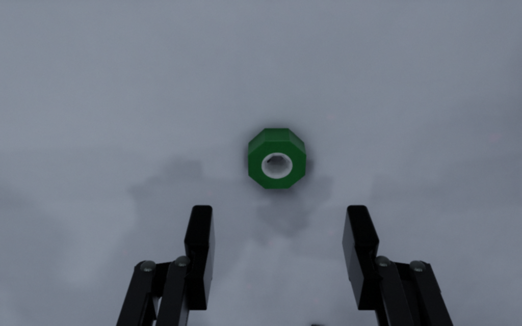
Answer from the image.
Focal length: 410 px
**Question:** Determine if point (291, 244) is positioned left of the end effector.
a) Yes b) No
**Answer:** b) No

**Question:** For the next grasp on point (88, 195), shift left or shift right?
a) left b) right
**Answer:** a) left

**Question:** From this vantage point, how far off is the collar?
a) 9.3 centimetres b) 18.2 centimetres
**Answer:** b) 18.2 centimetres

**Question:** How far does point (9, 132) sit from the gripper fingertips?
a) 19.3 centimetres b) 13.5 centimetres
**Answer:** b) 13.5 centimetres

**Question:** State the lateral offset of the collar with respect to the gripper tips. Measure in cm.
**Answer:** Right by 0.9 centimetres

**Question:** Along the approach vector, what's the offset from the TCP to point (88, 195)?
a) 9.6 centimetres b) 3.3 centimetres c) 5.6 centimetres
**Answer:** c) 5.6 centimetres

